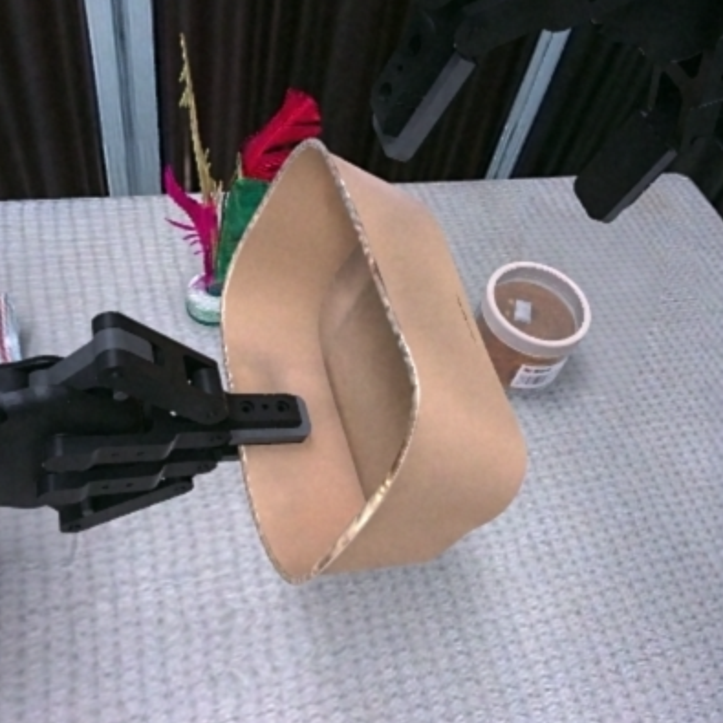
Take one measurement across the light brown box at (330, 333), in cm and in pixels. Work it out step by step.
Real size ≈ 17.9 cm
Opposite edges: (271, 183), (421, 563)
Apparent size = sqrt((421 - 271)^2 + (563 - 183)^2) = 409 px
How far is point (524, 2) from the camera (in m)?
0.186
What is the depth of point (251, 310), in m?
0.365
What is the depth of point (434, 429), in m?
0.243
